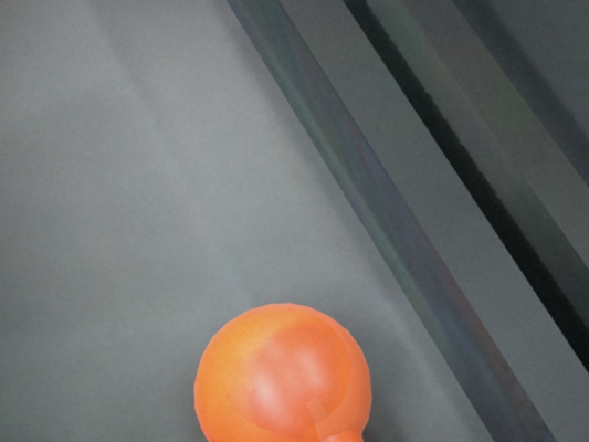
> From where the camera sits, does the spot at x=369, y=12 lie nearer than the spot at x=519, y=280?
No
> How far off is the spot at x=232, y=358 from the spot at x=361, y=358? Use a full sentence.
The Euclidean distance from the spot at x=361, y=358 to the spot at x=232, y=358 measures 5.5 cm.
> whats closer to the camera the spot at x=25, y=14 or the spot at x=361, y=358
Use a full sentence.
In the depth comparison of the spot at x=25, y=14 and the spot at x=361, y=358, the closer one is the spot at x=361, y=358.
> Could you check which is nearer to the camera, the spot at x=60, y=118 or the spot at x=420, y=250? Use a full sentence.
Between the spot at x=60, y=118 and the spot at x=420, y=250, the one closer to the camera is the spot at x=420, y=250.
